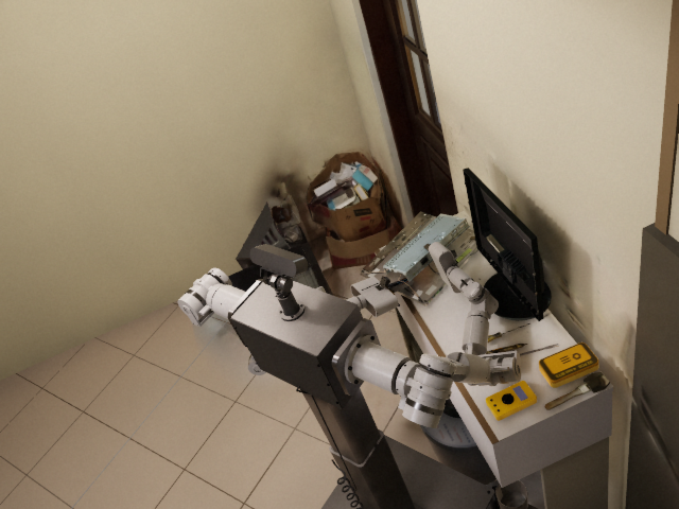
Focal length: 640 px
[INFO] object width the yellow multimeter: 0.07 m
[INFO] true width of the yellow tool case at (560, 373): 0.09 m
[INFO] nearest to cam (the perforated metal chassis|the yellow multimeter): the yellow multimeter
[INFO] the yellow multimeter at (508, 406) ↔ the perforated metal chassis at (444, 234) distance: 0.67 m
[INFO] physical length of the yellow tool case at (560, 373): 0.15 m
